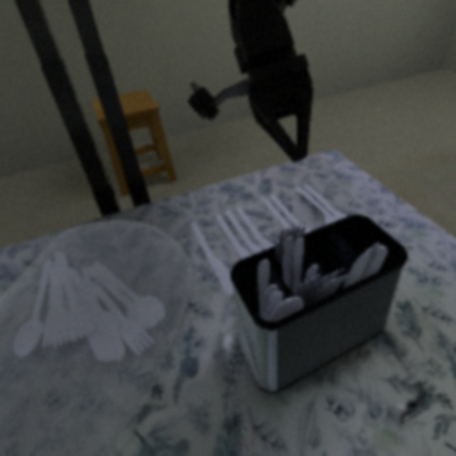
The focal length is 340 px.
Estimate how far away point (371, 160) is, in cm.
214.1
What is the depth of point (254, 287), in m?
0.39
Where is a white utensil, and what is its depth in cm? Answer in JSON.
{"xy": [283, 310], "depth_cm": 31.0}
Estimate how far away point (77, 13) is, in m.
0.73
